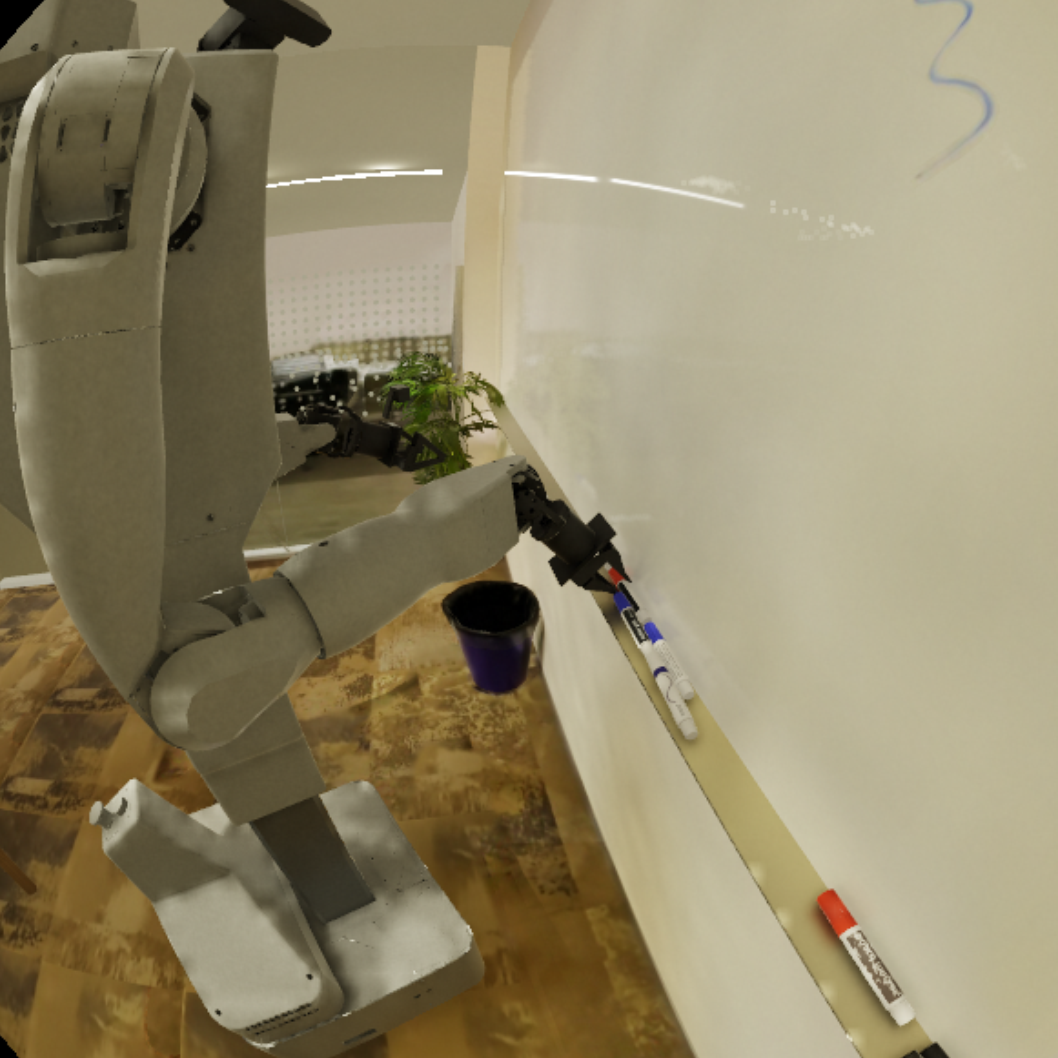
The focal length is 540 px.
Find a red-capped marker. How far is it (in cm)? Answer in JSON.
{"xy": [864, 953], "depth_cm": 29.5}
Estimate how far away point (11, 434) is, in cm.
25.1
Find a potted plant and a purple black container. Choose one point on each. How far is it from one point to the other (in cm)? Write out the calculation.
Potted plant: at (450, 443), depth ≈ 197.6 cm
Purple black container: at (512, 609), depth ≈ 182.4 cm
Gap across the image ≈ 66.6 cm
Depth gap = 197.6 - 182.4 = 15.2 cm
Distance = sqrt(gap across the image^2 + depth gap^2) = sqrt(66.6^2 + 15.2^2) = 68.3 cm
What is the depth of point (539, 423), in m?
1.341
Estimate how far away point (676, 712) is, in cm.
55.4
